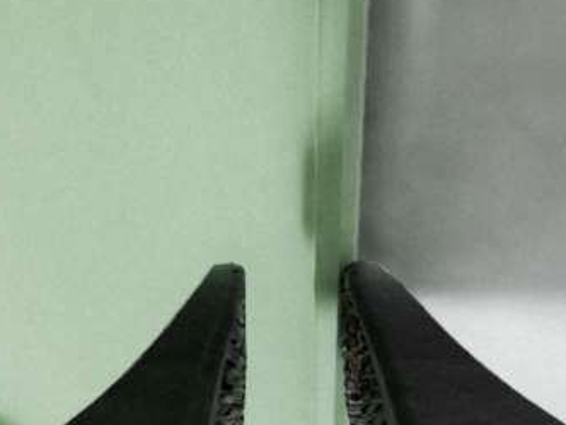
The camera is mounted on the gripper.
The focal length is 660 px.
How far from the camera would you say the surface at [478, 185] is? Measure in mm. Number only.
111
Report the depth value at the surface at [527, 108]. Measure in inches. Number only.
4.0
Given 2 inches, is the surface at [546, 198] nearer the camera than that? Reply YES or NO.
NO
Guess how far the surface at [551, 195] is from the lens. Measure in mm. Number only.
105
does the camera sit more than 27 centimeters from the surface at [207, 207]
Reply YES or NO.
NO
